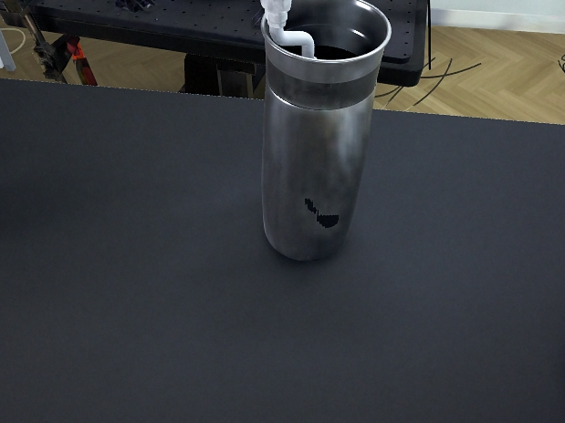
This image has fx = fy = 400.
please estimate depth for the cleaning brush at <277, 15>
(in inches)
9.3 inches
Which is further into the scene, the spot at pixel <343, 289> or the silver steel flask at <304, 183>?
The spot at pixel <343, 289>
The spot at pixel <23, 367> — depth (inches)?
13.8 inches
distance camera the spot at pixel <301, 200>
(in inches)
13.1 inches
